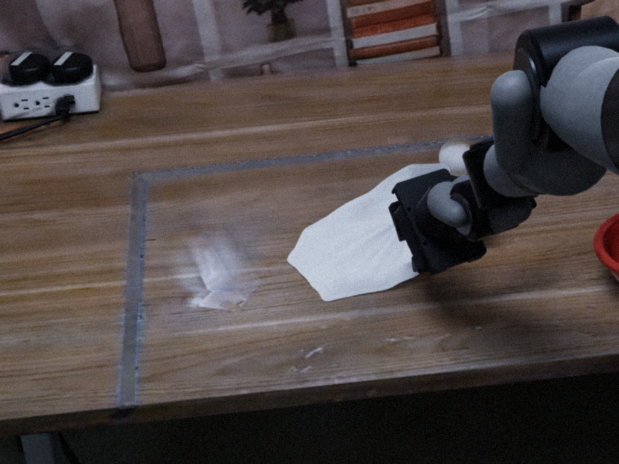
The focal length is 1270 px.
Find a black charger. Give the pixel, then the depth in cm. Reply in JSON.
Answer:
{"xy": [20, 70], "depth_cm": 179.4}

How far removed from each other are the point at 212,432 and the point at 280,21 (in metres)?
1.001

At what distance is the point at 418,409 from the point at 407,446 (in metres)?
0.112

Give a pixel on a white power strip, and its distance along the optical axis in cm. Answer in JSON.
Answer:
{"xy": [86, 92], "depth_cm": 180.1}

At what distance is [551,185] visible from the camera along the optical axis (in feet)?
3.042

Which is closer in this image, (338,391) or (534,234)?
(338,391)

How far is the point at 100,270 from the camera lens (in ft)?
4.841

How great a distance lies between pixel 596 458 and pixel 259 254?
1180 mm

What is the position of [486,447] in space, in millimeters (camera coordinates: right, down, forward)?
(343, 417, 2458)

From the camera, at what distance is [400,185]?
131.5 cm

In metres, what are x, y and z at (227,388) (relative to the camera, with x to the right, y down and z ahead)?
(-0.082, 0.157, 1.279)

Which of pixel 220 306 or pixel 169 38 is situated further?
pixel 169 38

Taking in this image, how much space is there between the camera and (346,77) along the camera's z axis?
187.5 cm

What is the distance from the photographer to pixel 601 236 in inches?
54.43

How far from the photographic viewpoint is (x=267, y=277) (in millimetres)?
1444

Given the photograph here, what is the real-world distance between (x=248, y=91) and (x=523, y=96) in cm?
102.4

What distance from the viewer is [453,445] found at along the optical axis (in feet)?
8.096

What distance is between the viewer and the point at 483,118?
5.707 ft

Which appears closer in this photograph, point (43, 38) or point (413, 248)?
point (413, 248)
